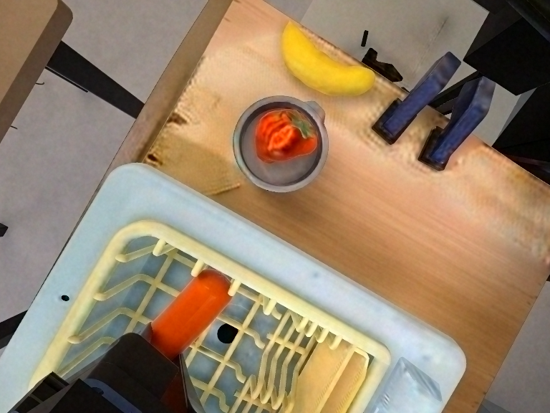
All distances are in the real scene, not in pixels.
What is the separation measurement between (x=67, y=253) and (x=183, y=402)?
0.109m

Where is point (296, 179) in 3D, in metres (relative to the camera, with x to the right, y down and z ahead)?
(0.017, -0.020, 0.219)

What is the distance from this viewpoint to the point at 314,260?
0.636 ft

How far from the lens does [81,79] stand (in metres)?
0.444

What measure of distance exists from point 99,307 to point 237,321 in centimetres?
9.6

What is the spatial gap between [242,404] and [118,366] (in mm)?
191

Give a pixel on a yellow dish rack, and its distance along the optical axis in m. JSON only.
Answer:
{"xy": [341, 387], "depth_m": 0.195}

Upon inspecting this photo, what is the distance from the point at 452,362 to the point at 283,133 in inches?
7.25

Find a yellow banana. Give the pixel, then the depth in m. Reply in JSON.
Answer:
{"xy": [294, 52], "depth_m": 0.239}

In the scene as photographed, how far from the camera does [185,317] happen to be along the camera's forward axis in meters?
0.185

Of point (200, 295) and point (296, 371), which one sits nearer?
point (200, 295)

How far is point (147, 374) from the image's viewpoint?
94 millimetres

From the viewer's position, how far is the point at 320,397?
0.614ft

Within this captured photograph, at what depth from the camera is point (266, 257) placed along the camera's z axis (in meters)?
0.188

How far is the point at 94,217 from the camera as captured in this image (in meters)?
0.185

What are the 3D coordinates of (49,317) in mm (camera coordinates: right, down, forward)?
(-130, 64, 187)

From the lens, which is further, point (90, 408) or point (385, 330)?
point (385, 330)

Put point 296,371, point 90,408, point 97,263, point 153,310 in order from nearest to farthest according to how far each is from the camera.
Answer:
point 90,408, point 97,263, point 296,371, point 153,310

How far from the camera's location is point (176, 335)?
18.5cm
